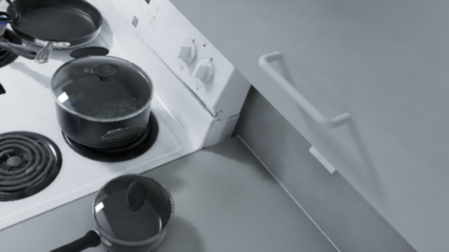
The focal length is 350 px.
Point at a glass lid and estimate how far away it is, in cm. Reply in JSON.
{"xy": [136, 216], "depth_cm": 65.8}
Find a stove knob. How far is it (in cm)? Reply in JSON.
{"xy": [182, 53], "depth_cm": 83.2}
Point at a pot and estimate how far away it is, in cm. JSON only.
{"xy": [90, 129], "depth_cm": 78.3}
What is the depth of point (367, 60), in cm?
29.1
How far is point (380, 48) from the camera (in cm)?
28.0
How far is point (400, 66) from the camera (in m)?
0.272
